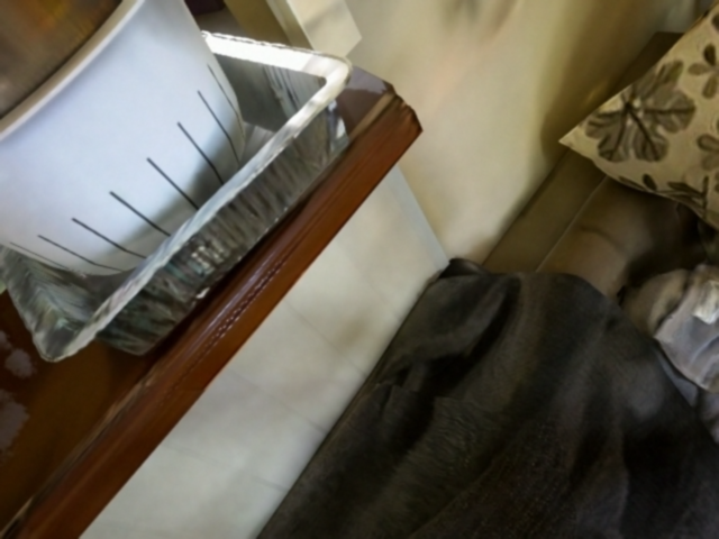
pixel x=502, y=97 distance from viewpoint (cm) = 61.7
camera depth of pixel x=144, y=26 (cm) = 28.8
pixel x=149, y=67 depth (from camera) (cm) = 29.5
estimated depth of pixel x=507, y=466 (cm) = 54.4
